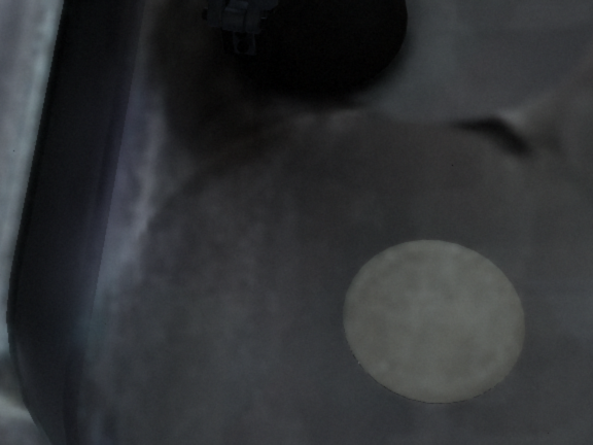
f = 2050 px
Check whether the distance from the camera to point (213, 228) is below 15 inches.
A. No
B. Yes
Answer:
A
Point (423, 361) — depth?
A. 11.8 inches
B. 6.9 inches
C. 20.3 inches
D. 34.8 inches
Answer:
D
What depth would a depth sensor at the camera report for point (306, 272)?
A. 35.5 inches
B. 8.7 inches
C. 71.7 inches
D. 17.5 inches
Answer:
A
